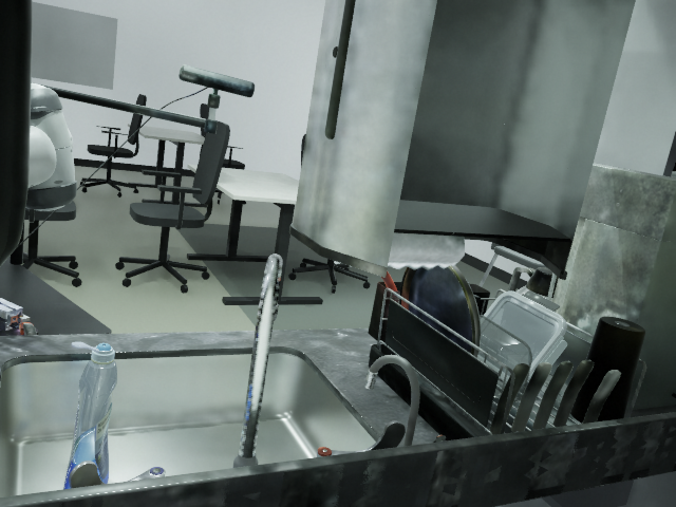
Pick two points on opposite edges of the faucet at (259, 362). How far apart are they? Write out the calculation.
Physical size ≈ 23.8 cm
Opposite edges: (246, 458), (276, 253)
Size in the image = √((276 − 246)² + (458 − 253)²) = 207 px
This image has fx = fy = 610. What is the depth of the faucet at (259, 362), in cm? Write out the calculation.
Distance = focal length × physical size ÷ size in the image = 610 × 23.8 ÷ 207 = 70.1 cm
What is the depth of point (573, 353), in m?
1.09
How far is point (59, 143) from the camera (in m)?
1.04
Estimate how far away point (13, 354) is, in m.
1.01
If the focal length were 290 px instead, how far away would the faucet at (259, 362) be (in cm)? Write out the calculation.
Distance = focal length × physical size ÷ size in the image = 290 × 23.8 ÷ 207 = 33.3 cm
